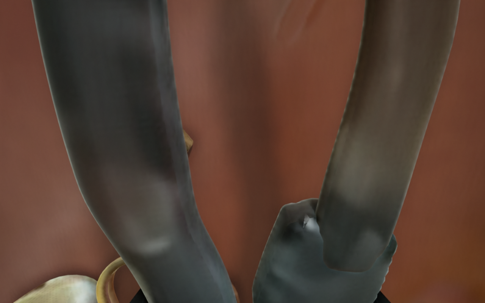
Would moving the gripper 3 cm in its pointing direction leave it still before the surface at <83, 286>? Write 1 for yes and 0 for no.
1
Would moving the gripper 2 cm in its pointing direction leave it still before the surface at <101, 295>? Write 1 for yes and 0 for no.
1
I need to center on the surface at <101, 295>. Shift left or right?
left
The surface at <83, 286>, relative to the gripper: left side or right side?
left
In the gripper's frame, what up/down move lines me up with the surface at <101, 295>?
down by 3.4 cm
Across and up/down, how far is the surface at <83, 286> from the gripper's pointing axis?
left by 6.0 cm, down by 4.4 cm
